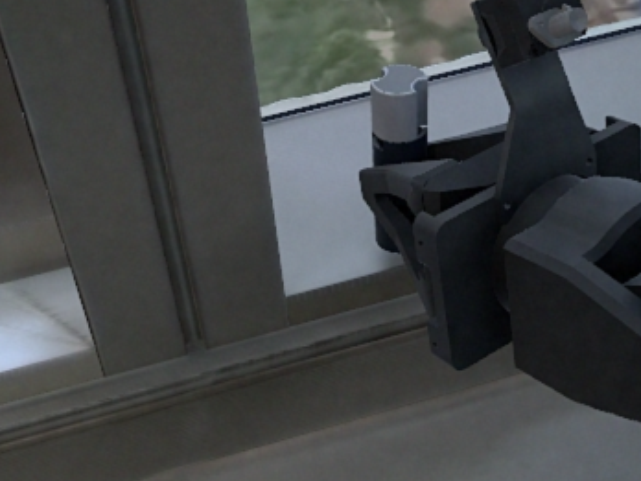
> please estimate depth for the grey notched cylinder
464 millimetres.
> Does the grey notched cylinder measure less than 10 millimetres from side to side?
No.
